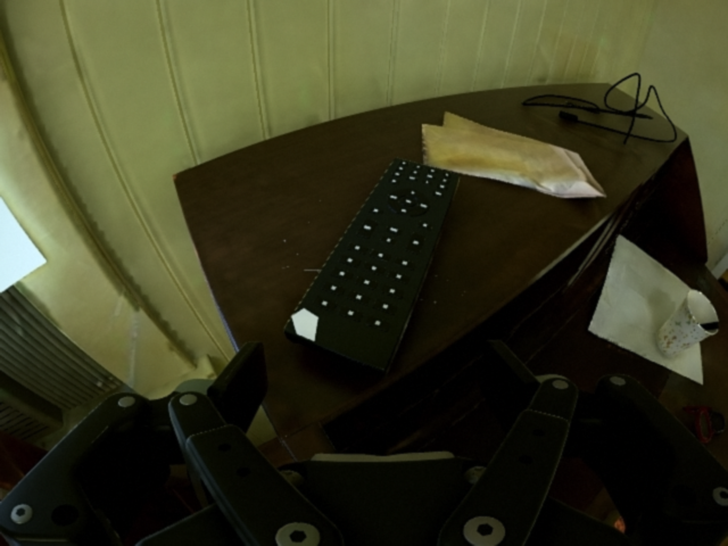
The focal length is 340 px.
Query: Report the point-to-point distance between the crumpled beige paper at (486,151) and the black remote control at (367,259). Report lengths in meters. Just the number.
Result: 0.195
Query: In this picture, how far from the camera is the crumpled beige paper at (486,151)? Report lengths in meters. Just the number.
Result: 0.292
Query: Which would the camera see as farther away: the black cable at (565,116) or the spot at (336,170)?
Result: black cable at (565,116)
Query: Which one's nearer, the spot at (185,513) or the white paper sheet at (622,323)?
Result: white paper sheet at (622,323)
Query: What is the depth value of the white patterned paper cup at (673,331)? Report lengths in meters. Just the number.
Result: 0.386
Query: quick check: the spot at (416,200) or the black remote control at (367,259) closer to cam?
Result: black remote control at (367,259)
